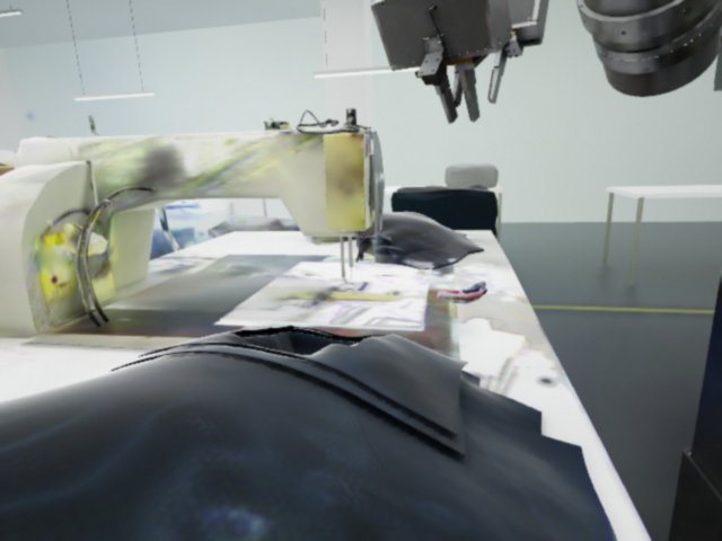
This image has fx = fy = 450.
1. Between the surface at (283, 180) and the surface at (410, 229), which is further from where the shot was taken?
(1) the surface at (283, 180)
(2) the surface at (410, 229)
(2)
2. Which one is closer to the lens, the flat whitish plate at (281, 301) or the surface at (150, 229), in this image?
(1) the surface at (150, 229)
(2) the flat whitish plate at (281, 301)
(2)
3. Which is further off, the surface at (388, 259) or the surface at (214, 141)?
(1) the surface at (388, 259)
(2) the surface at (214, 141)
(1)
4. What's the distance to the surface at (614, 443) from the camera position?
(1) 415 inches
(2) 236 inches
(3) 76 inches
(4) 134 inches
(3)
